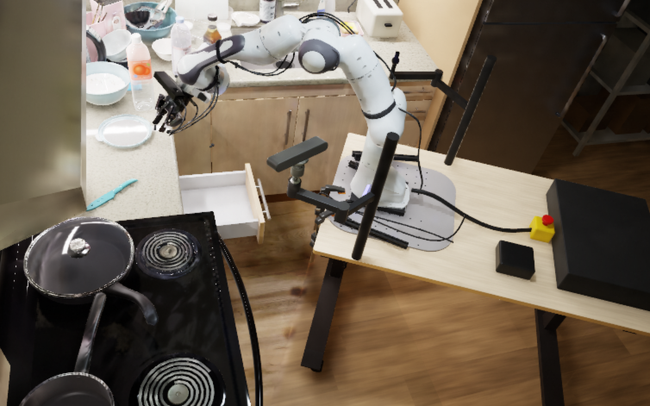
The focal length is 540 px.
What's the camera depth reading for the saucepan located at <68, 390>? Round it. About 1.2 m.
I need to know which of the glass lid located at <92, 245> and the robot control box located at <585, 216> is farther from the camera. The robot control box is further.
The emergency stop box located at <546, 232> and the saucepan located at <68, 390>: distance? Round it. It comes to 1.6 m.
